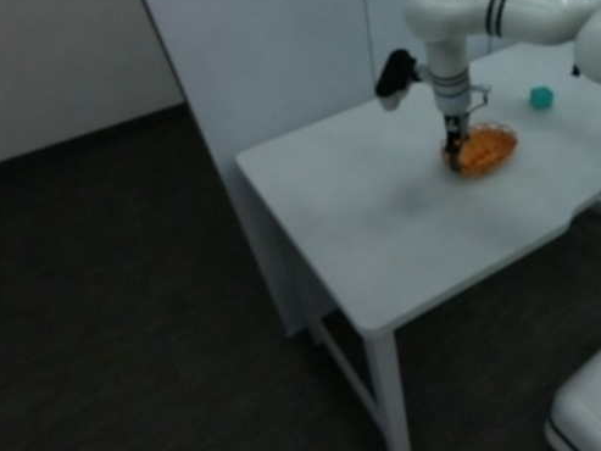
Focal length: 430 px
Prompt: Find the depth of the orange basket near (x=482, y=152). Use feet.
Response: 2.8 feet

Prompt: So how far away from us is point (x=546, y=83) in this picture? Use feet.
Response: 3.3 feet

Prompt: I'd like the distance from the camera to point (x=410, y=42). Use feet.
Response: 3.5 feet

